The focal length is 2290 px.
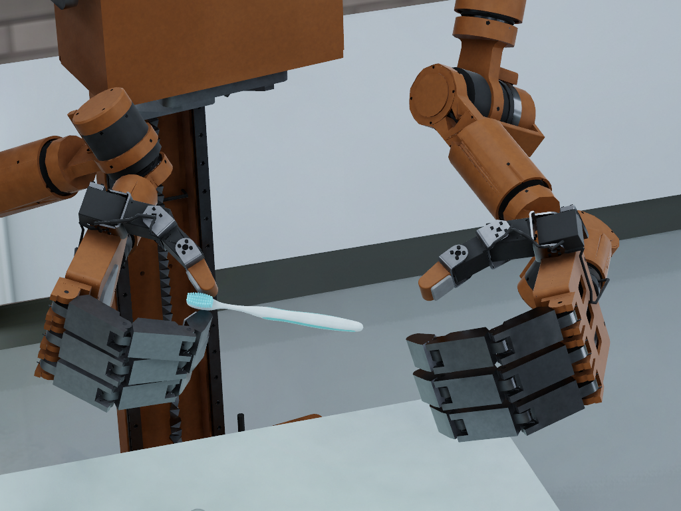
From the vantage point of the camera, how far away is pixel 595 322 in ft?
7.41

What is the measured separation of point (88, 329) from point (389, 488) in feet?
1.34

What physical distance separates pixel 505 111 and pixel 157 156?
436mm

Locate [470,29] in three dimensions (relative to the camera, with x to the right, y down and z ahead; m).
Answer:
(0.151, -0.262, 2.651)

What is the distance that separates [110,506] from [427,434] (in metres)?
0.36

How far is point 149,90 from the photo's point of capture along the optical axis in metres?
2.57

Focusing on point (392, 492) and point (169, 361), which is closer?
point (169, 361)

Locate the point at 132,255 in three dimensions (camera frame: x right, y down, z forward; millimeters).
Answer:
(-272, 0, 2989)

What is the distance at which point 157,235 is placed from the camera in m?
2.26

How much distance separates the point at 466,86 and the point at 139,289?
24.00 inches

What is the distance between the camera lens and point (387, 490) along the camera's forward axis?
2.43 meters

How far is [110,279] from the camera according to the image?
2287 mm

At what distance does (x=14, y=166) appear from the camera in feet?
8.33

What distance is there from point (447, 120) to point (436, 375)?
511mm

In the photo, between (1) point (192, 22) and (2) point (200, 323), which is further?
(1) point (192, 22)

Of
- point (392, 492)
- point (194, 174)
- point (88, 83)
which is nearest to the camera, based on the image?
point (392, 492)

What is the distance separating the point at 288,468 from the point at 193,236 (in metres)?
0.60

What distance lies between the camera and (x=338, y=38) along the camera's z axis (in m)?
2.66

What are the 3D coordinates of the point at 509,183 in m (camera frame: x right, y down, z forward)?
(0.184, -0.079, 2.500)

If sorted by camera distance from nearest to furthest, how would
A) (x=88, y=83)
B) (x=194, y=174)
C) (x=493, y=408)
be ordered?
(x=493, y=408) → (x=88, y=83) → (x=194, y=174)

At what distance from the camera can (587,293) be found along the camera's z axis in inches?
88.74

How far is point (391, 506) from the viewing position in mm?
2404

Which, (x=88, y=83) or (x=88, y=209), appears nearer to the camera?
(x=88, y=209)
